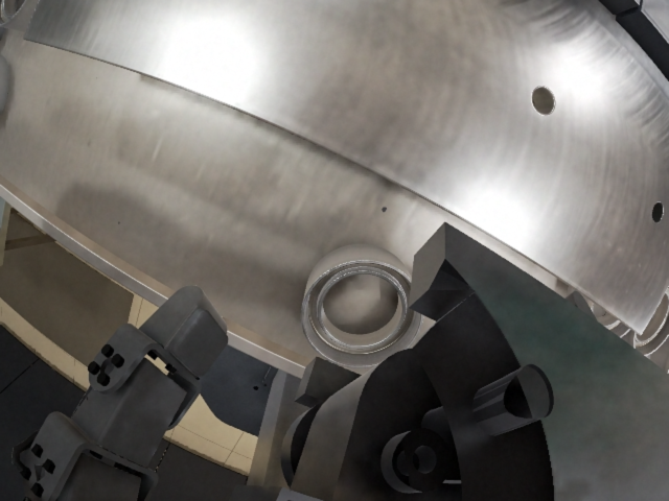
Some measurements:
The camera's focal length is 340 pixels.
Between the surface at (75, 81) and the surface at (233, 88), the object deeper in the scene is the surface at (75, 81).
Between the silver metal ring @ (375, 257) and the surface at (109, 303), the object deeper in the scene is the surface at (109, 303).
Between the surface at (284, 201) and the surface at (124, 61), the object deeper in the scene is the surface at (284, 201).
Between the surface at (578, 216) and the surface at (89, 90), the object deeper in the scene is the surface at (89, 90).
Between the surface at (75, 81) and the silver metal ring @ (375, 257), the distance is 0.247m.
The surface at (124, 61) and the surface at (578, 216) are 0.193m apart.
